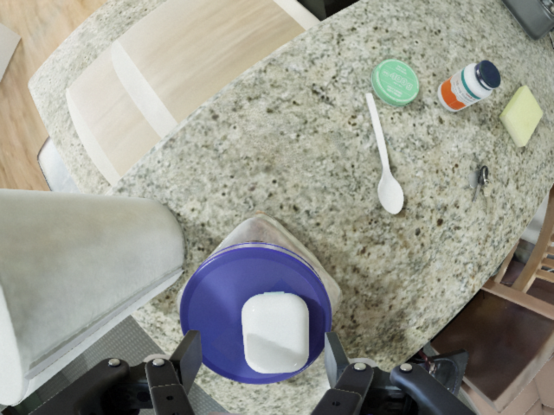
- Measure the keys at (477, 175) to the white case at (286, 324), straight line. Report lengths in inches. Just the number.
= 15.2
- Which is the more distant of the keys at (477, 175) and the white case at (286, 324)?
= keys
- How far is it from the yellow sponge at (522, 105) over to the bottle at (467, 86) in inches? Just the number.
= 7.8
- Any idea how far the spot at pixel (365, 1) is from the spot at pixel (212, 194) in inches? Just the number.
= 15.5
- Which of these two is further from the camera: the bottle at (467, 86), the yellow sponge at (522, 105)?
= yellow sponge
